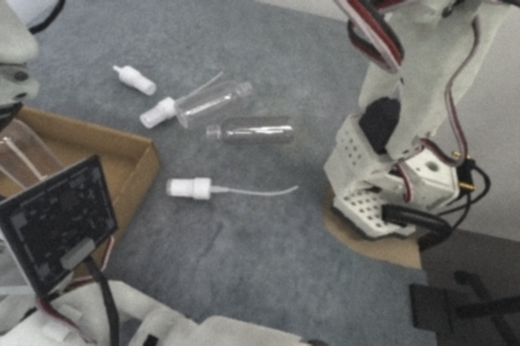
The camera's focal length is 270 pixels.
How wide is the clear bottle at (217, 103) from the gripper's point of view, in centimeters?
~3.6 cm
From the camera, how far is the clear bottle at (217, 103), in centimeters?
~34.4 cm
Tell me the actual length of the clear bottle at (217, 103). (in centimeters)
~10.9 cm
